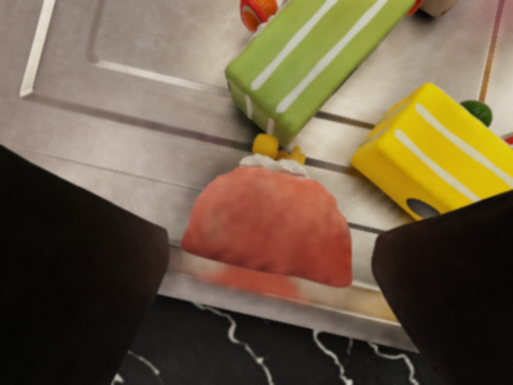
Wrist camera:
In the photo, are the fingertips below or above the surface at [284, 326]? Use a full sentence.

In the photo, the fingertips are above the surface at [284, 326].

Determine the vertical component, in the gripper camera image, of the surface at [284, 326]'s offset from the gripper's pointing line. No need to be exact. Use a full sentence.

The up/down move of the end effector in its own frame that lines it up with the surface at [284, 326] is 6 cm down.

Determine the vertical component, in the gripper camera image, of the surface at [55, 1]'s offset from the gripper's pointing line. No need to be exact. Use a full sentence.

The up/down move of the end effector in its own frame that lines it up with the surface at [55, 1] is 7 cm up.

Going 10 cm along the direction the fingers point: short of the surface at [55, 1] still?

No

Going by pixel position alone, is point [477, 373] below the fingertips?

Yes.

